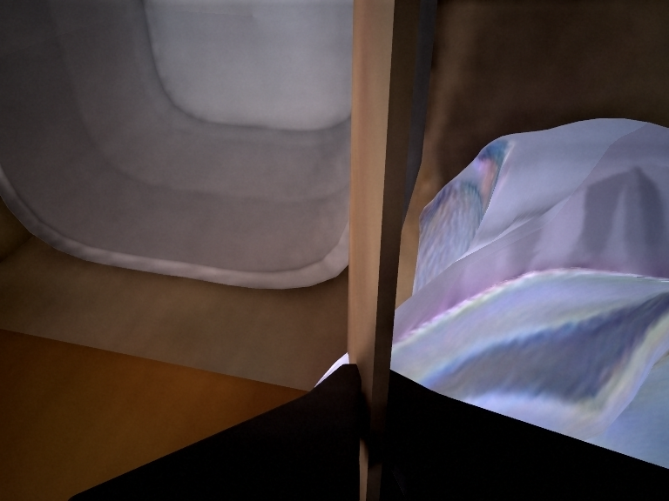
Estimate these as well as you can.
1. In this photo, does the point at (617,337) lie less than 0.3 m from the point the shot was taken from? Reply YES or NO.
YES
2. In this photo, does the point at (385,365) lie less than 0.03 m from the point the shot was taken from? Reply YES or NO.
NO
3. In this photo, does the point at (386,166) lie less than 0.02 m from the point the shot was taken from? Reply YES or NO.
NO
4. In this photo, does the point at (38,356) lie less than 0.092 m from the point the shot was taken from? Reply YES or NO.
NO
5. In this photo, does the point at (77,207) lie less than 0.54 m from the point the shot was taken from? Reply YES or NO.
YES
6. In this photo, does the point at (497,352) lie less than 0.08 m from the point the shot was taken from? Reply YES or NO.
NO
